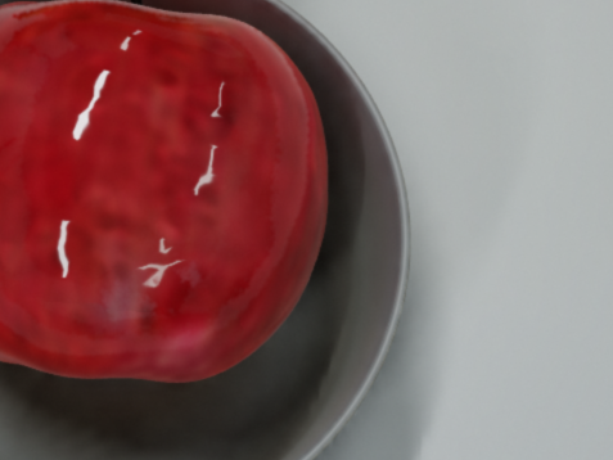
<question>Point [453, 130] is how far from the camera? Use mm. Spell it out.</question>
<answer>six hundred forty-four millimetres</answer>
<question>how about point [368, 86], is it farther than 300 millimetres from the camera
Return a boolean.</question>
<answer>true</answer>
<question>How far are the red apple at [68, 135] and point [496, 279] from each other? Use mm. Spell it out.</question>
<answer>one hundred eighteen millimetres</answer>
<question>How far back from the lens is the red apple at [68, 135]? Use mm. Spell it out.</question>
<answer>five hundred fifty-four millimetres</answer>
